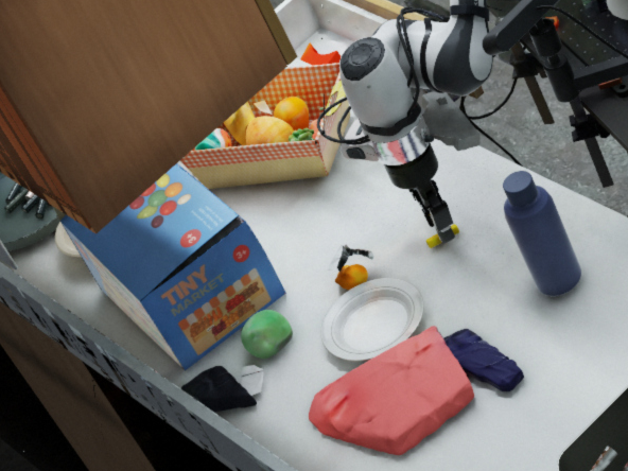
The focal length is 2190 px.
Depth to the dark blue cloth at pixel (477, 354), please. Report lengths in metres. No need to be exact.
Answer: ~3.1 m.
Depth to the white plate at pixel (374, 302), please. Report lengths in metres. No need to be exact.
Answer: ~3.2 m.
Find the depth of the door at pixel (279, 38). Report lengths in metres. No need to be exact.
Answer: ~2.9 m.
The door at pixel (279, 38) is how far from the green toy at pixel (261, 339)? Report lengths in metres. No need to be exact.
Answer: ~0.6 m.
Estimate how far from the lens the spot at pixel (456, 217) is. Report lengths in metres. No need to be exact.
Answer: ~3.3 m.
From the viewpoint of this shot, is the green toy at pixel (261, 339) under 7 m away? Yes or no?
Answer: Yes.
Under 1.7 m from the camera, the pink cloth at pixel (419, 403)? Yes or no?
Answer: No.
Camera distance of the blue water bottle at pixel (556, 257)? Report lengths in metres. No need to be exact.
Answer: ~3.1 m.
